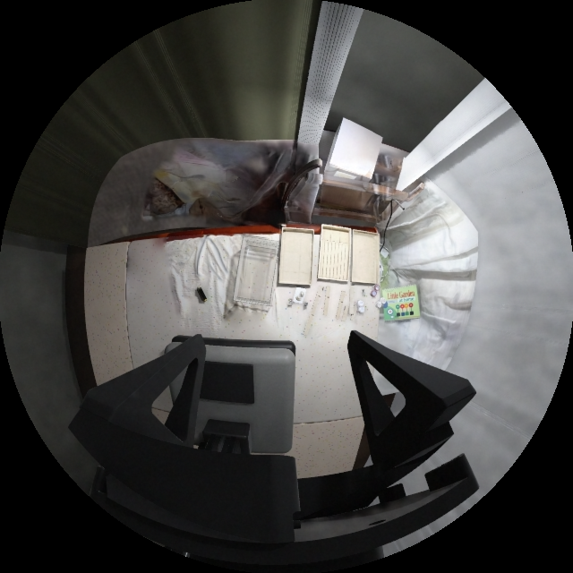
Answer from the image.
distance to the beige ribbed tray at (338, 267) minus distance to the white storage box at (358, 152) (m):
0.303
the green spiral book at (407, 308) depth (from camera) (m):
0.820
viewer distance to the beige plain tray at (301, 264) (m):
0.791
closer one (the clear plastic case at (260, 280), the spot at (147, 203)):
clear plastic case at (260, 280)
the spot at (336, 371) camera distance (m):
0.800
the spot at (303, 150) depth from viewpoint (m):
0.523
